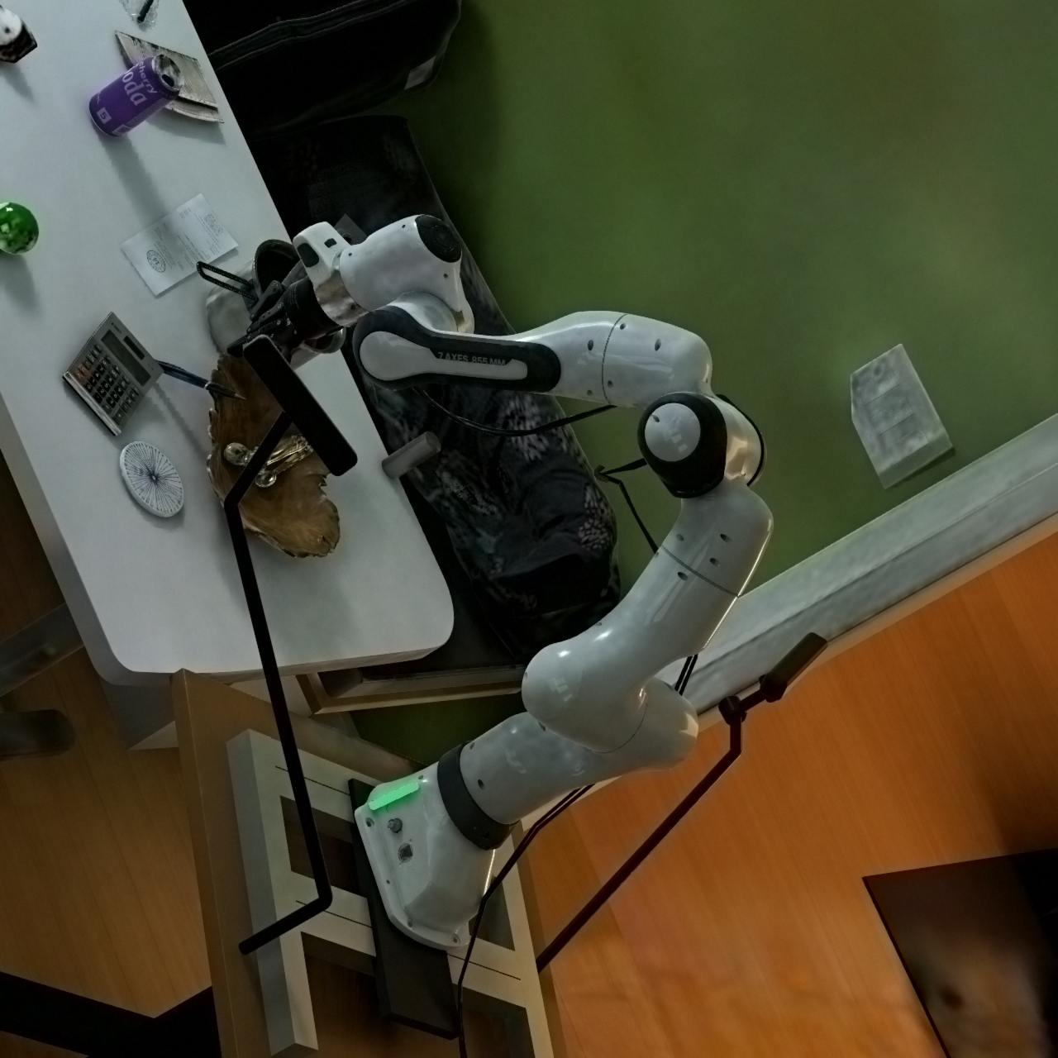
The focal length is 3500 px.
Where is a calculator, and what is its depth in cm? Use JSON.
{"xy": [112, 348], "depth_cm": 436.3}
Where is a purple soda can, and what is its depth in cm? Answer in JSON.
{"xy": [150, 73], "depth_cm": 456.3}
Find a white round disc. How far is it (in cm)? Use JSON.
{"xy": [137, 473], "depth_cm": 429.5}
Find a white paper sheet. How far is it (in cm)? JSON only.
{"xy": [167, 254], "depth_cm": 459.9}
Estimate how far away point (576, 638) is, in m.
4.06
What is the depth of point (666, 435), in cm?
400.6
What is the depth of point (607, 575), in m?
5.16
